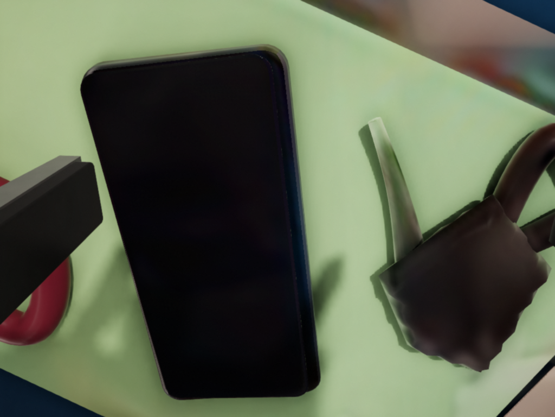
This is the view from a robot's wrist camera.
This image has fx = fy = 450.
Q1. Which one's nearer, point (50, 302) or the smartphone at (187, 161)?
A1. The smartphone at (187, 161)

Q2. what's the gap in depth from point (173, 94) to point (41, 370)
A2. 70 mm

Q3. What's the depth of point (118, 2) in this frame?
A3. 158 mm

Q4. distance camera point (407, 18)
A4. 157 mm

